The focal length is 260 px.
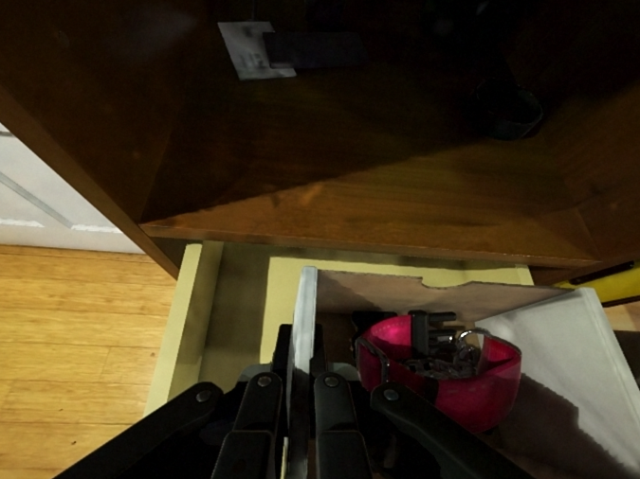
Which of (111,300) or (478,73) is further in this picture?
(111,300)

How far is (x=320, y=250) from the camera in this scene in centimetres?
29.5

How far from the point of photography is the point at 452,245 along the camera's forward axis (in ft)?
0.630

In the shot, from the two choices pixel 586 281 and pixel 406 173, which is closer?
pixel 406 173

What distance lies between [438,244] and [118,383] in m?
1.337

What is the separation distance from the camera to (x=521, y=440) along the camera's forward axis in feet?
0.503

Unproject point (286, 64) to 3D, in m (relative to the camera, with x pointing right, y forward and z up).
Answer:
(-0.032, 0.246, 0.162)

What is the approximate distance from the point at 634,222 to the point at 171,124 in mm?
343

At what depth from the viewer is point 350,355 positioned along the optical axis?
0.586 ft

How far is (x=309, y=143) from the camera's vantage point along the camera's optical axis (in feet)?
0.709

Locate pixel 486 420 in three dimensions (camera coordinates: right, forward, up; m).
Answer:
(0.083, 0.131, -0.091)

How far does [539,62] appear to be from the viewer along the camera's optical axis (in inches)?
11.01

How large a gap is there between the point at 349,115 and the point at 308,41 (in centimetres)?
9.9

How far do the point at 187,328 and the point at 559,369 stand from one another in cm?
22.6

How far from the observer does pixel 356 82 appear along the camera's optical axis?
26.1 cm

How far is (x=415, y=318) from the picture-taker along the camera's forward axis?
0.158 metres
